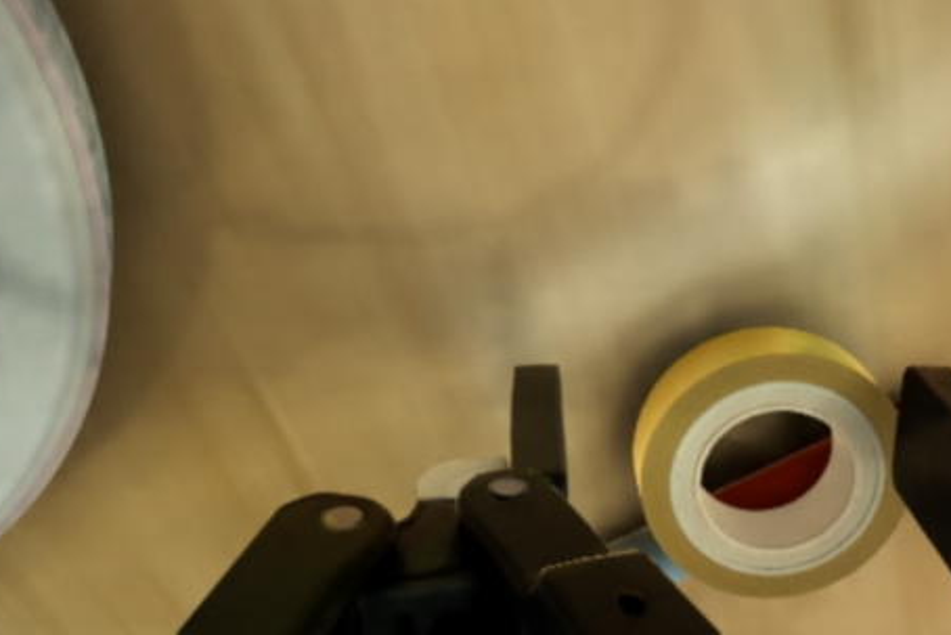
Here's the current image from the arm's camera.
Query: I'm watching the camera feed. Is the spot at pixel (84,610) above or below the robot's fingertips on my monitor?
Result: below
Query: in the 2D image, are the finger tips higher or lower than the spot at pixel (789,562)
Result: higher
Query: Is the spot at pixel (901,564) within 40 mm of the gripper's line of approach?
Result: no
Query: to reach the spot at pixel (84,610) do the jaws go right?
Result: no
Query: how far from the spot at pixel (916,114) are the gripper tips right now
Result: about 57 mm
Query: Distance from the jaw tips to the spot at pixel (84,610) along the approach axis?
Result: about 12 mm
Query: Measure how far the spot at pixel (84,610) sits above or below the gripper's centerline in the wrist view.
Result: down: 45 mm
